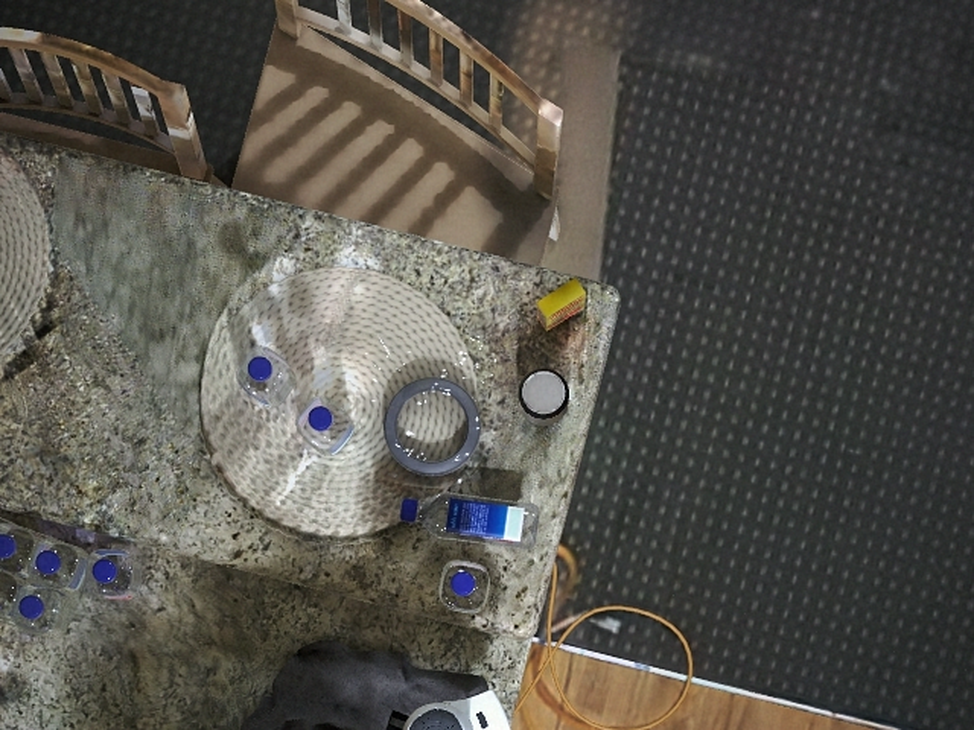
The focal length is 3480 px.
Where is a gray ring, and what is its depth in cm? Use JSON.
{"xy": [414, 377], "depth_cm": 456.2}
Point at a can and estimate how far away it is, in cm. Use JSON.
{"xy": [534, 390], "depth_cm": 448.6}
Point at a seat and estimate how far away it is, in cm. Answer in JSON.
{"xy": [423, 158], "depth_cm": 493.5}
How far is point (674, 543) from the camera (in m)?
5.551
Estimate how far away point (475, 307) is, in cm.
461.9
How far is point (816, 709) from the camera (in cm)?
551.6
